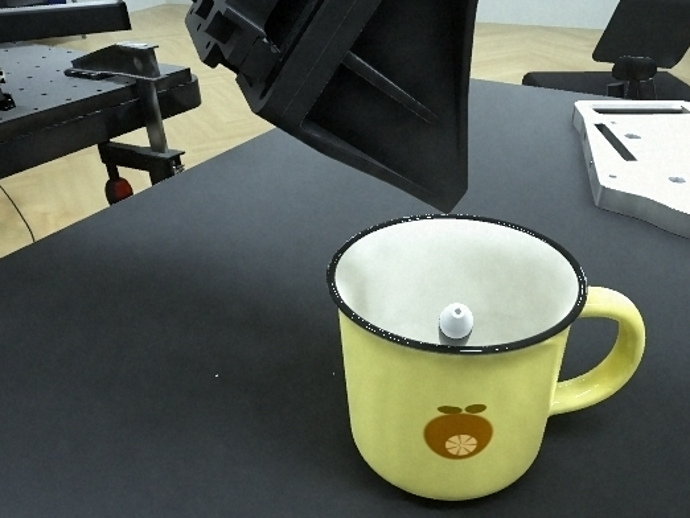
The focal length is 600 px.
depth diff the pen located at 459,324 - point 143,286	-22.0 centimetres
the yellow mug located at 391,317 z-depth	27.6 centimetres
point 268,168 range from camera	54.5 centimetres
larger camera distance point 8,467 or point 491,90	point 491,90
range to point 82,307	36.9 centimetres
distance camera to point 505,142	58.5 centimetres
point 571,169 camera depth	52.2 centimetres
